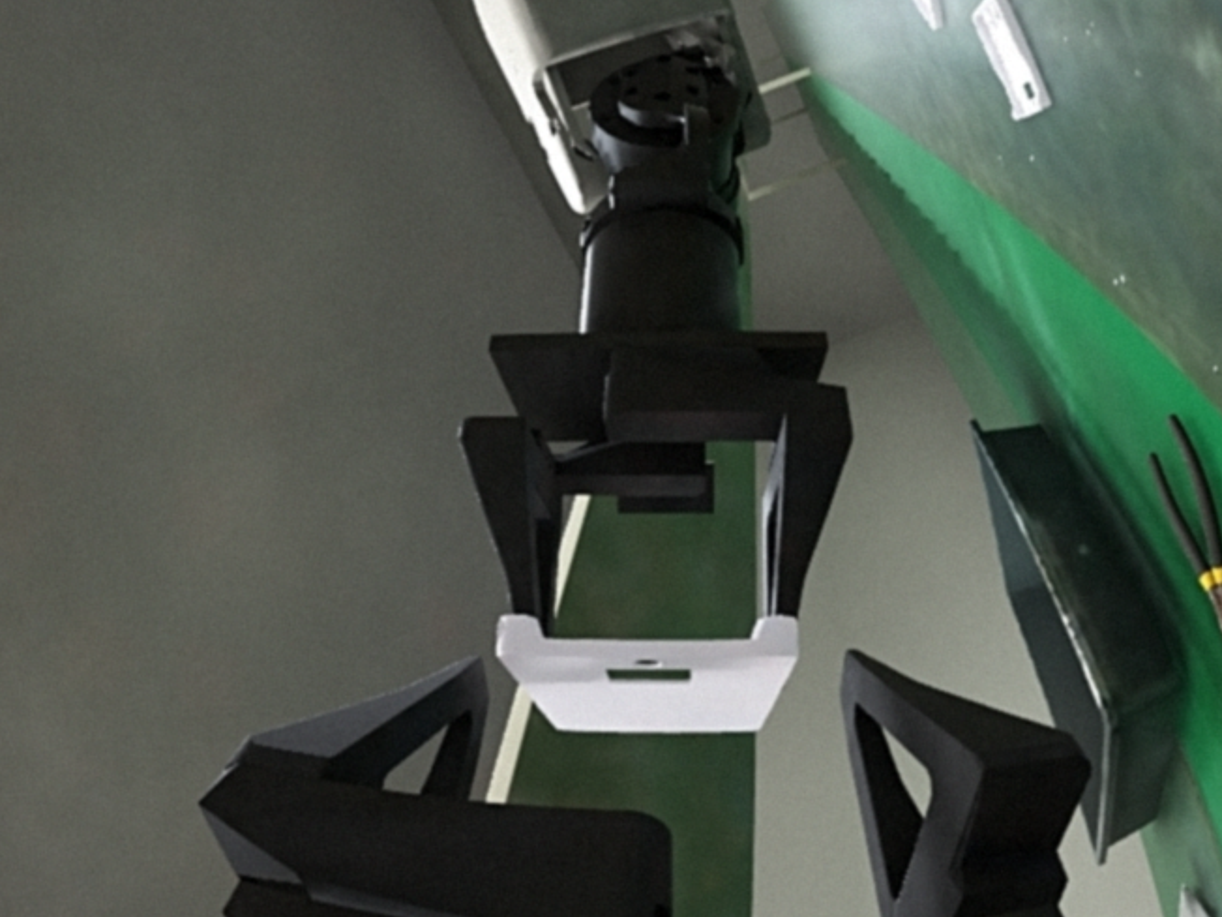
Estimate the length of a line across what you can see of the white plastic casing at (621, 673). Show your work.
Physical size ≈ 6.7 cm
Endpoints: (509, 673), (790, 673)
Size in the image = 790 - 509 = 281 px
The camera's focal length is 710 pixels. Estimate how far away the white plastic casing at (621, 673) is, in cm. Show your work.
Distance from the camera = focal length × physical size / size in the image = 710 × 6.7 / 281 = 16.9 cm
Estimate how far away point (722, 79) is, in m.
0.270
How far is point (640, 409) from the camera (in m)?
0.199
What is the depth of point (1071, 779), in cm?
8.8
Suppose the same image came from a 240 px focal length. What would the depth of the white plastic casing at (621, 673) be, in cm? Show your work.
Distance from the camera = focal length × physical size / size in the image = 240 × 6.7 / 281 = 5.7 cm
